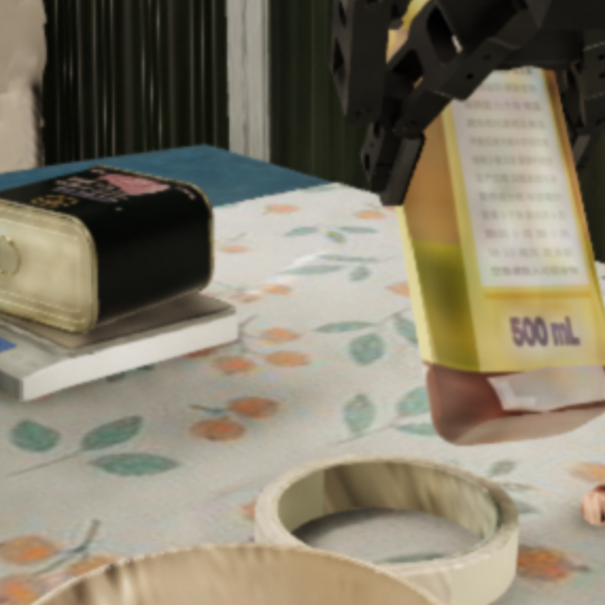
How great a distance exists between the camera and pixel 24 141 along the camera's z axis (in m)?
1.473

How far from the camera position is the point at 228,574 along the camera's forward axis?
40.0cm

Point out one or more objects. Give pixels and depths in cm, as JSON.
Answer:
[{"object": "black rectangular tin", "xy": [58, 260], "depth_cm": 67.3}, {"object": "digital scale", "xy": [22, 357], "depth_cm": 66.0}, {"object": "yellow bottle", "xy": [508, 206], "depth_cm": 48.0}]

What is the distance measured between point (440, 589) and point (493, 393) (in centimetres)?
6.6

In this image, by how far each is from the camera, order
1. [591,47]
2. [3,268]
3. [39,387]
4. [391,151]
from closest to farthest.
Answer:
[591,47], [391,151], [39,387], [3,268]

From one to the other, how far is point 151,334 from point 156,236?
4.7 centimetres

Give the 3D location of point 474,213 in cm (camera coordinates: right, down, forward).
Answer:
(5.8, -3.0, 47.7)

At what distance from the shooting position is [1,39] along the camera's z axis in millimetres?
1485

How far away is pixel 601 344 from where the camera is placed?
47.4 centimetres

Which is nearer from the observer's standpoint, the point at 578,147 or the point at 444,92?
the point at 444,92

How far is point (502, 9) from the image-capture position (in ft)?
1.449

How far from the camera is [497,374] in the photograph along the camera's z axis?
1.514ft

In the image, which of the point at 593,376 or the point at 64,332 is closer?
the point at 593,376

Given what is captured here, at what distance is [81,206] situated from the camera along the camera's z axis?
67.6 cm

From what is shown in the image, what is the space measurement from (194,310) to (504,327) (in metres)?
0.272

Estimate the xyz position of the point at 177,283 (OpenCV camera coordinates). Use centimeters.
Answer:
(-6.1, -0.9, 70.5)

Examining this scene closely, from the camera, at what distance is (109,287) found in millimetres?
666
